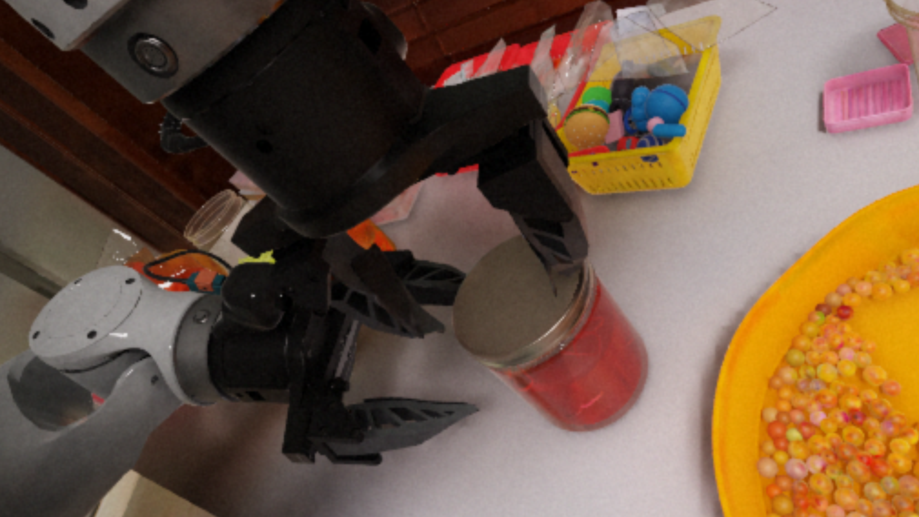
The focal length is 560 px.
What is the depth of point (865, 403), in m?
0.268
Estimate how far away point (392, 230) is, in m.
0.626
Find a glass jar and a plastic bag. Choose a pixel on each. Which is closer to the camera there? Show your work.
Glass jar: at (601, 341), depth ~ 29.8 cm
Plastic bag: at (725, 10), depth ~ 42.3 cm
Depths: 29.8 < 42.3
Closer: glass jar
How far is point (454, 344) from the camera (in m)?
0.456
